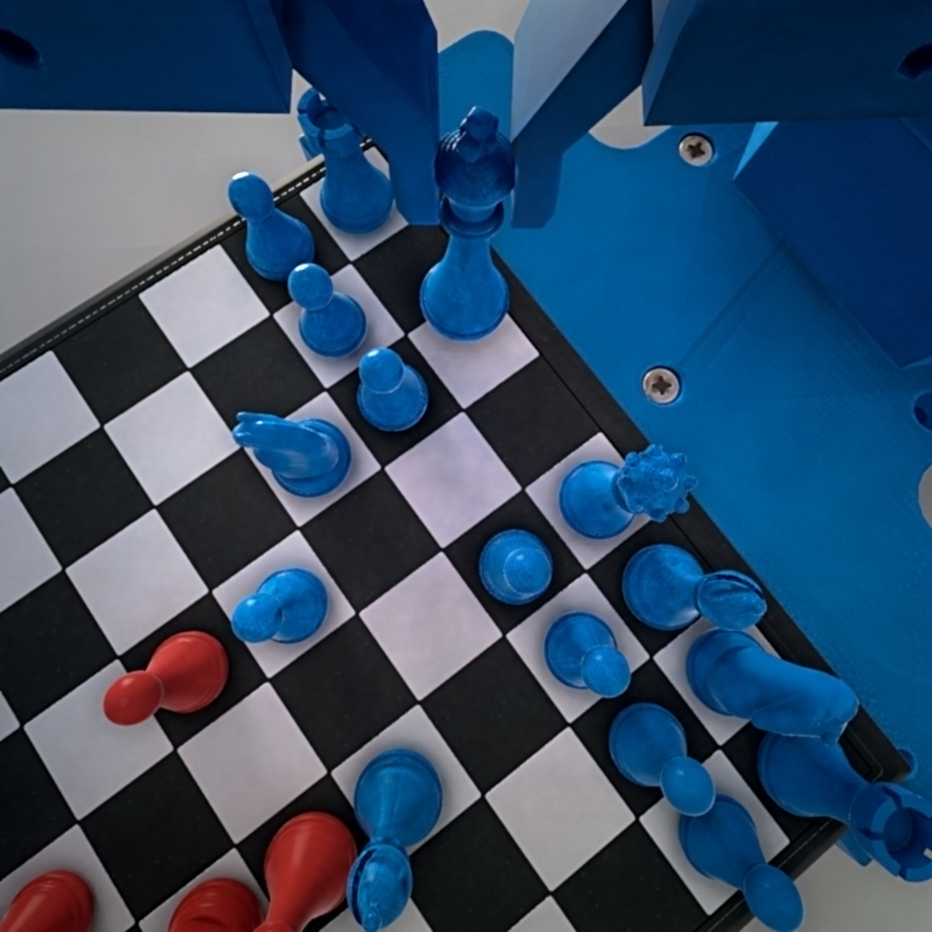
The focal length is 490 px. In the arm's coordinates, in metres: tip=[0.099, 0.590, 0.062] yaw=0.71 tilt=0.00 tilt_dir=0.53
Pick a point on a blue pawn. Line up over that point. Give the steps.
Blue pawn: at (272, 607)
Where the gripper would land: (421, 325)
Gap right in the image ≈ -0.020 m
Gap up in the image ≈ -0.060 m
Image right, in the arm's axes = (cos(yaw), sin(yaw)) = (cos(0.71), sin(0.71)) = (0.758, 0.652)
Image up, in the arm's axes = (-sin(yaw), cos(yaw)) = (-0.652, 0.758)
Move = gap right × image right + gap up × image up = -0.020 × (0.758, 0.652) + (-0.060) × (-0.652, 0.758) = (0.024, -0.059) m
New position = tip + move = (0.099, 0.590) + (0.024, -0.059) = (0.123, 0.531) m
Length of the move = √(0.024² + (-0.059)²) = 0.064 m
Already lined up (within 0.02 m)? 0.064 ≥ 0.02, so no
